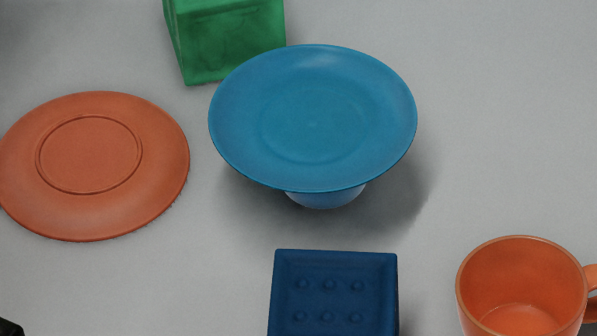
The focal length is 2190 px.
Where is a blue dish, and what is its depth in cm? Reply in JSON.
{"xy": [284, 134], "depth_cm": 102.5}
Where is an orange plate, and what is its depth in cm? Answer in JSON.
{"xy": [125, 141], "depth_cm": 107.7}
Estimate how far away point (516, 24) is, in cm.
112.9
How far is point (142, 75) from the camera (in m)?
1.117
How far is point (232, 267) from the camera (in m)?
1.034
